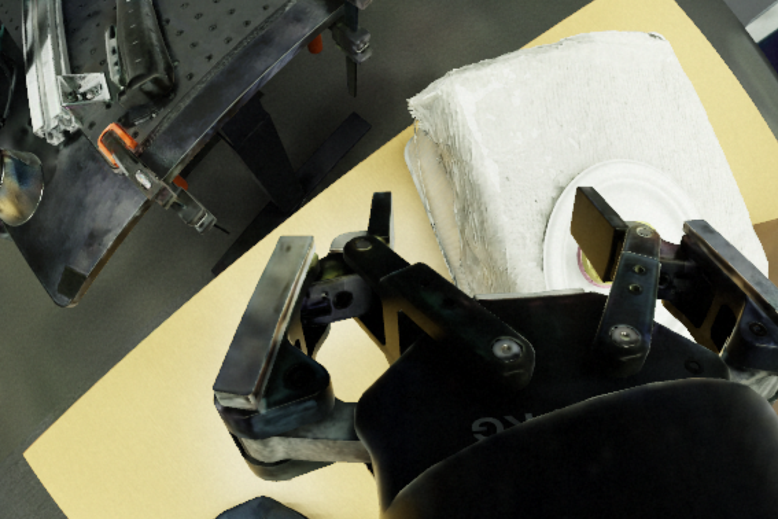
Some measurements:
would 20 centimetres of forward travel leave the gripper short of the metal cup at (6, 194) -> No
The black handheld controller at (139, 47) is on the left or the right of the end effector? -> Left
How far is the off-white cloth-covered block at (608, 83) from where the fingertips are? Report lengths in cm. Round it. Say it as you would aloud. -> Twenty-six centimetres
